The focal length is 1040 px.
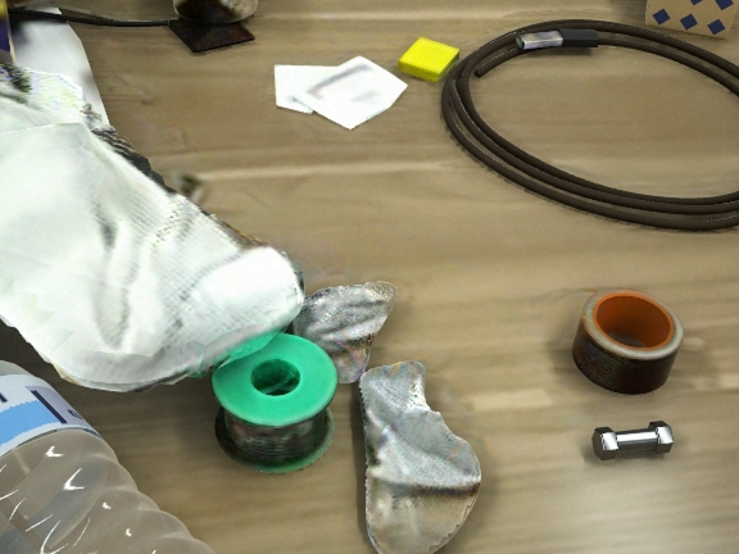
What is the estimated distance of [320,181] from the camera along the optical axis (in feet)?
1.830

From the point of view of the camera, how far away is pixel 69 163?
438mm

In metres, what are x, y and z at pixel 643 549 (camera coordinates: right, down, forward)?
(0.106, 0.105, 0.398)

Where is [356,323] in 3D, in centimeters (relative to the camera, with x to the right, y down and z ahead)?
(-0.6, 2.1, 46.4)

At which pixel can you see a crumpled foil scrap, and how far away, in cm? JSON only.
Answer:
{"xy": [406, 503], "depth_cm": 39.3}

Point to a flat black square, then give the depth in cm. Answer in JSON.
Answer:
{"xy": [191, 33], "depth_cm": 65.5}

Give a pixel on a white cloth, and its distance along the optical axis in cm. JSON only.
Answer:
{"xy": [169, 300], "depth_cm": 40.5}

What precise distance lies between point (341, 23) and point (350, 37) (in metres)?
0.019

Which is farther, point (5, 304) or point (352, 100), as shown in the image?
point (352, 100)

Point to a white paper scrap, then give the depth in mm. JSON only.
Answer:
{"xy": [352, 96], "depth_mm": 618}

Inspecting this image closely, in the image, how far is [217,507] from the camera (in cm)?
40.0

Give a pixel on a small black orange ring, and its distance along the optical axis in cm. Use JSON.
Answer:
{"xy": [631, 366], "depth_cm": 44.4}

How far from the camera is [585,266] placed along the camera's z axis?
1.710 feet

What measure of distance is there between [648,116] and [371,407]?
1.004 feet

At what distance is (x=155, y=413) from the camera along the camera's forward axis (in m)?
0.432

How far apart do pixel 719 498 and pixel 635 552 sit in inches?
1.89

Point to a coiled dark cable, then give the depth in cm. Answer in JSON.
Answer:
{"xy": [535, 40], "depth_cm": 66.7}

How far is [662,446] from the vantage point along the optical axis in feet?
1.398

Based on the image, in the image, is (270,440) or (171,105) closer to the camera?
(270,440)

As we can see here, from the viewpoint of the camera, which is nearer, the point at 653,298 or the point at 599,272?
the point at 653,298

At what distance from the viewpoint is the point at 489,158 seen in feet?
1.889

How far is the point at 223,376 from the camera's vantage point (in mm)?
408

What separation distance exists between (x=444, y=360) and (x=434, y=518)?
0.301ft
